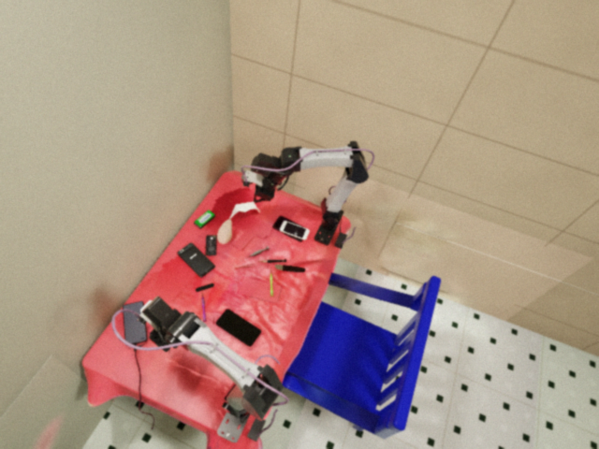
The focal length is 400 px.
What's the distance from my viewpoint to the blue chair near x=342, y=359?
1.71m.
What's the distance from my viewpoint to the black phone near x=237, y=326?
1.48m.
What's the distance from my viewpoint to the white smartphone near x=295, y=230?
1.74m.
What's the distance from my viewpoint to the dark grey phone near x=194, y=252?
1.64m.
